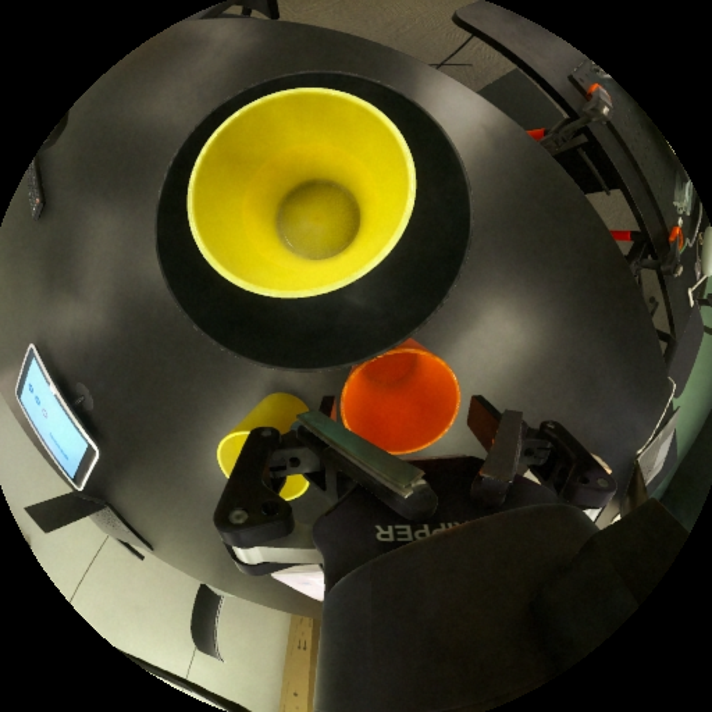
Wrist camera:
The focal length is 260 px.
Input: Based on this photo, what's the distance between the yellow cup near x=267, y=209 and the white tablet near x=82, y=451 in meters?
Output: 0.513 m
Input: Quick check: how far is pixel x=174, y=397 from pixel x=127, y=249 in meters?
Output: 0.184 m
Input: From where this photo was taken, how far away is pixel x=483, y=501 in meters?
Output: 0.064 m
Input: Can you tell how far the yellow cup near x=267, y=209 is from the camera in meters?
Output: 0.125 m
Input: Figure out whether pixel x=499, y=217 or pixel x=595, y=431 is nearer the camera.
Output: Pixel x=499, y=217
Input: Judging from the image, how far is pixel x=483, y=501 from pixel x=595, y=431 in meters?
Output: 0.412 m
